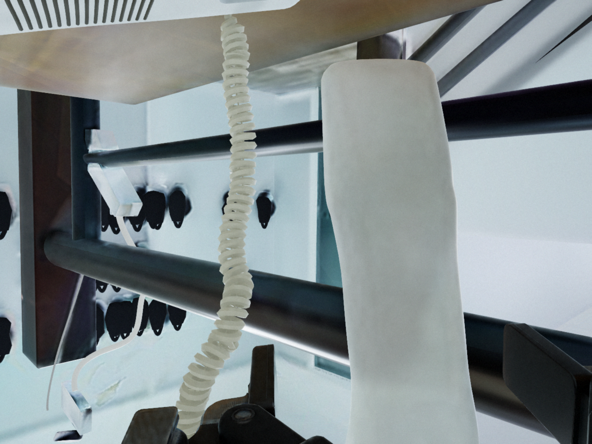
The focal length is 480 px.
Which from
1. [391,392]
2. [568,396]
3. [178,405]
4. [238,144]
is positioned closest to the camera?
[568,396]

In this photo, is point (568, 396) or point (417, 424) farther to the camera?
point (417, 424)

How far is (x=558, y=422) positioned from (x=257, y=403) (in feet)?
0.269

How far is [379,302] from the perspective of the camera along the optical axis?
0.171m

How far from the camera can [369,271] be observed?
6.78 inches

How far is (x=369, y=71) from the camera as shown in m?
0.196

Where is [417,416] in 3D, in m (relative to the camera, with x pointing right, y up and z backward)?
(0.044, -0.070, -0.171)

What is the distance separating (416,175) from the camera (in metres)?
0.180

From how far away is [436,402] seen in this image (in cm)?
17.1

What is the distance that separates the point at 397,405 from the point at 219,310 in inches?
3.25

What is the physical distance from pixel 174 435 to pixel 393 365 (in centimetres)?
9.0

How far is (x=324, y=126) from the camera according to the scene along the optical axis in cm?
19.5

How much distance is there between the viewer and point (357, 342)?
0.172m

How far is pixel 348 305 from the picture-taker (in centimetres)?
17.6

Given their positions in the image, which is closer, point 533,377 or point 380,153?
point 533,377

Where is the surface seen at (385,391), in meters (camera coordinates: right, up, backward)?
(0.032, -0.060, -0.170)

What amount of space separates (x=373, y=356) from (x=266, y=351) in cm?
4.4
